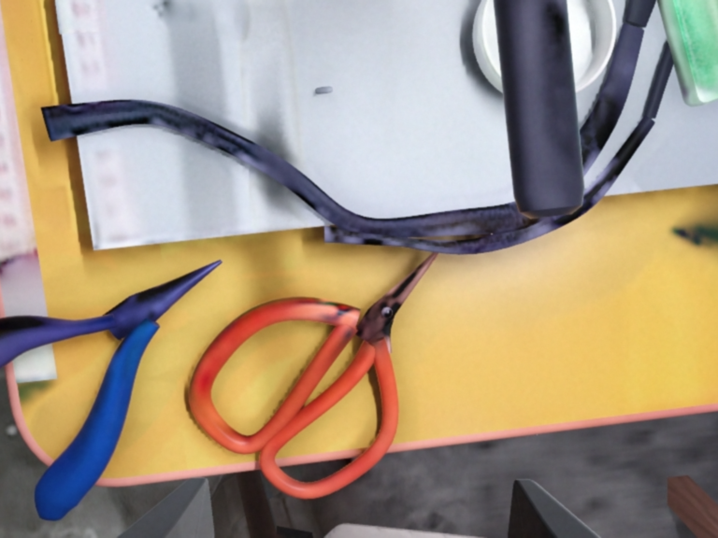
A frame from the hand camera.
Measure the straight-line distance from the spot at pixel (x=91, y=200) to the green lighter @ (x=701, y=24). Report lengths in cm. Number only.
Answer: 23.8
Depth estimate for the long dark strap @ (x=80, y=117), please. Report lengths in cm. Number only.
Answer: 24.3
Using depth, how far is the spot at pixel (x=576, y=2) from the red scissors @ (x=205, y=414)? Report lengths in cm. Number only.
Answer: 21.8
distance the long dark strap @ (x=80, y=117) and the pliers @ (x=136, y=318)
Report lengths in cm. Number only.
Answer: 7.8
